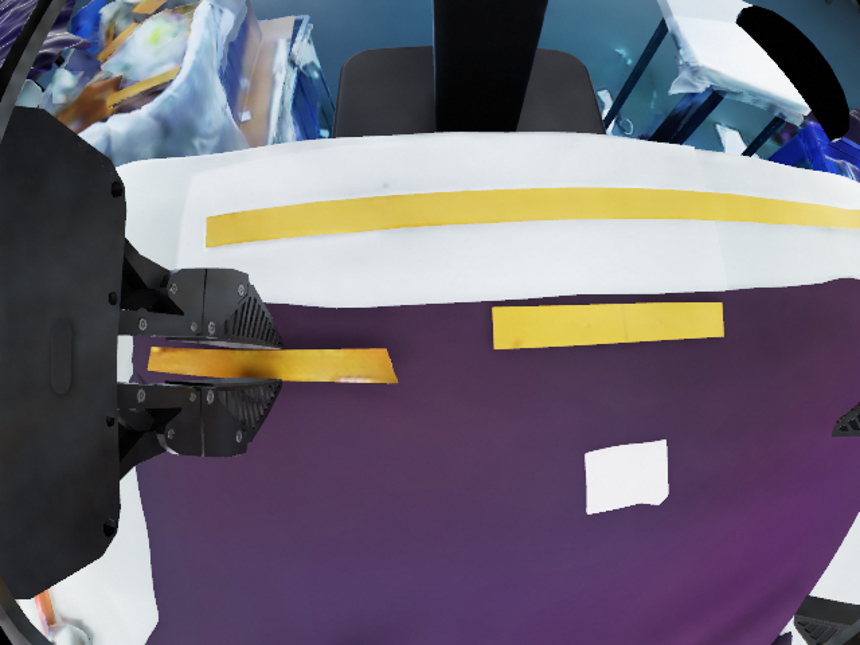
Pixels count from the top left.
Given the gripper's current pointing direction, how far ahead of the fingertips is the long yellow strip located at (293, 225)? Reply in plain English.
Approximately 0.052 m.
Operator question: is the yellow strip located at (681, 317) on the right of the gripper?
yes
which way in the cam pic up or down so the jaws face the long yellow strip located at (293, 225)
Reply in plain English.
Up, toward the long yellow strip located at (293, 225).
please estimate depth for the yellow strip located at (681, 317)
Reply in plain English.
Maybe 0.243 m.
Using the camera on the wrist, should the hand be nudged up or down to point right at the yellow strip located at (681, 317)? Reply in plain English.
Head up to aim at the yellow strip located at (681, 317).
